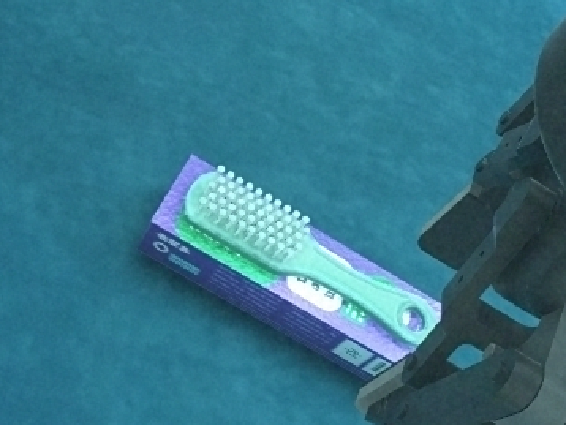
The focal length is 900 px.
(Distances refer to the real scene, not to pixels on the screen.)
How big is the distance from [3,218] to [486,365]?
1.188ft

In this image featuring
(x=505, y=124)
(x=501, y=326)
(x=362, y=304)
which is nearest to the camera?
(x=501, y=326)

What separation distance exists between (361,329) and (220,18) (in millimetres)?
247

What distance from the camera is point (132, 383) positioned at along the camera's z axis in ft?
1.588

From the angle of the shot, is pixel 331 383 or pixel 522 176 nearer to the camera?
pixel 522 176

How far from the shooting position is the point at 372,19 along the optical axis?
681 mm

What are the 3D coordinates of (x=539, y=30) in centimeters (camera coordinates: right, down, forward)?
(21.5, -15.2, 75.1)

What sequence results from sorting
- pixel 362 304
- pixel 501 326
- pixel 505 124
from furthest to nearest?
pixel 362 304, pixel 505 124, pixel 501 326

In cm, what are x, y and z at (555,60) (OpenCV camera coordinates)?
(5.8, -3.2, 19.1)

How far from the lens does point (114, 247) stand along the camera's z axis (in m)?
0.518

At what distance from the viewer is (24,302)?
0.484 metres

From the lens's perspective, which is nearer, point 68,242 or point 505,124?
point 505,124

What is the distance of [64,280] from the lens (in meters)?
0.498

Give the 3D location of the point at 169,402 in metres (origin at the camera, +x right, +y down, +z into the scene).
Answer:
(-0.061, 0.102, 0.486)

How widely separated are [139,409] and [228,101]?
0.706 ft

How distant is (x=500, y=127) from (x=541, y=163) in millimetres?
57

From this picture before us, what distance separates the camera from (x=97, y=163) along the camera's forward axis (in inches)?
21.21

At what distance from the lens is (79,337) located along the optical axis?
0.486m

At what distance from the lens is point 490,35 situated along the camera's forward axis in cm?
72.5

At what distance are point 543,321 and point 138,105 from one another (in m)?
0.405

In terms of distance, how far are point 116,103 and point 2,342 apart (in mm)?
167

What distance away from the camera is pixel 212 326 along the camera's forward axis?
0.517 meters
